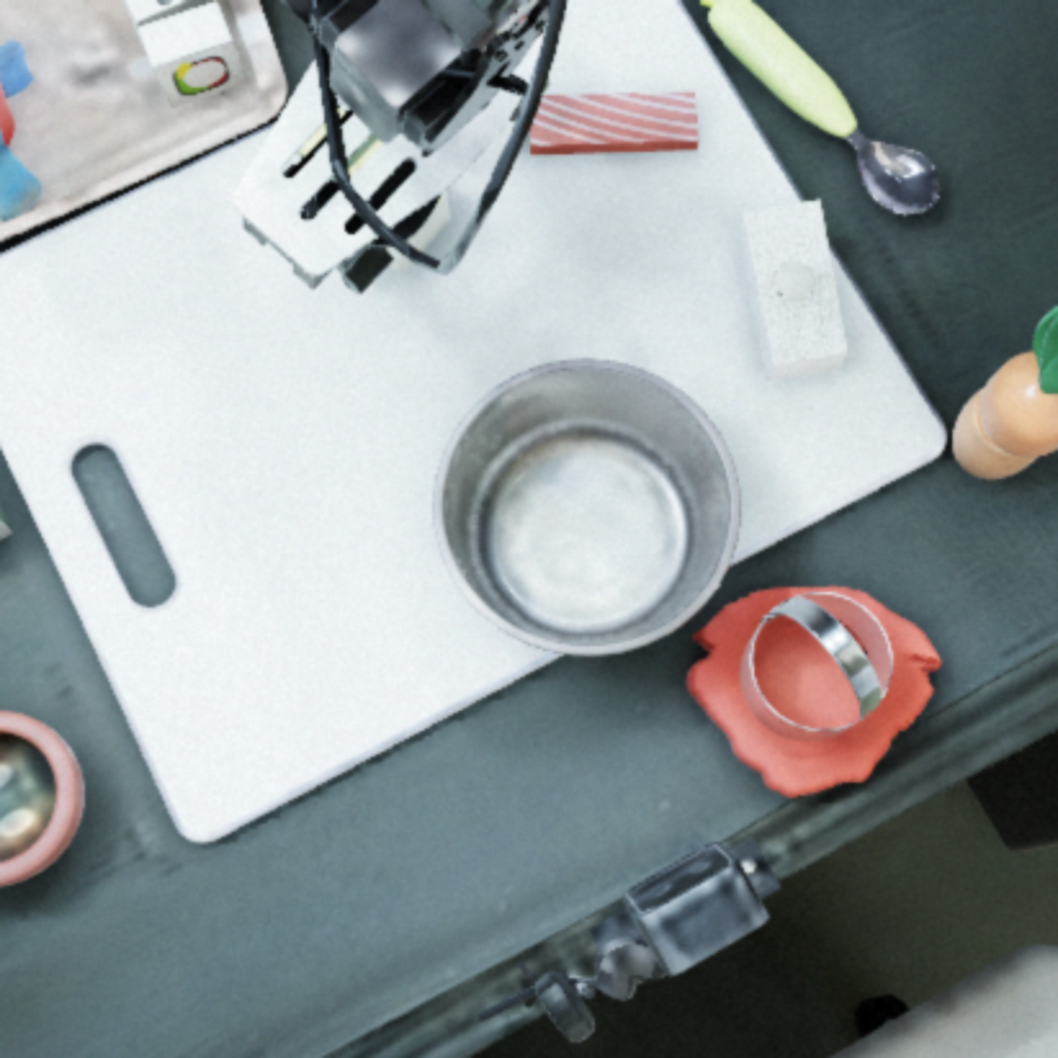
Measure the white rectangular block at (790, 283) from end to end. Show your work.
Real size ≈ 7.4 cm
Edge pixels: (776, 206), (807, 375)
Size in the image = √((807 - 776)² + (375 - 206)²) = 172 px
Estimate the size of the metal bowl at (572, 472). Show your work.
Real size ≈ 12.1 cm
Edge pixels: (433, 507), (741, 507)
Size in the image = 741 - 433 = 308 px
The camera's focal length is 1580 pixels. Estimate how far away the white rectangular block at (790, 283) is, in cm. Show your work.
Distance from the camera = focal length × real size / size in the image = 1580 × 7.4 / 172 = 68.0 cm
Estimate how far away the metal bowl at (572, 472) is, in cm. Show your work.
Distance from the camera = focal length × real size / size in the image = 1580 × 12.1 / 308 = 62.1 cm
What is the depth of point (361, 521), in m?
0.671
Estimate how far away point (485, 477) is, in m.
0.666
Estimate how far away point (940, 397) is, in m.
0.691
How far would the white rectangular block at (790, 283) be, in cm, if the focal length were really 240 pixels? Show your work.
Distance from the camera = focal length × real size / size in the image = 240 × 7.4 / 172 = 10.3 cm
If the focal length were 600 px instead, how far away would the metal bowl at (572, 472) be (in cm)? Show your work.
Distance from the camera = focal length × real size / size in the image = 600 × 12.1 / 308 = 23.6 cm
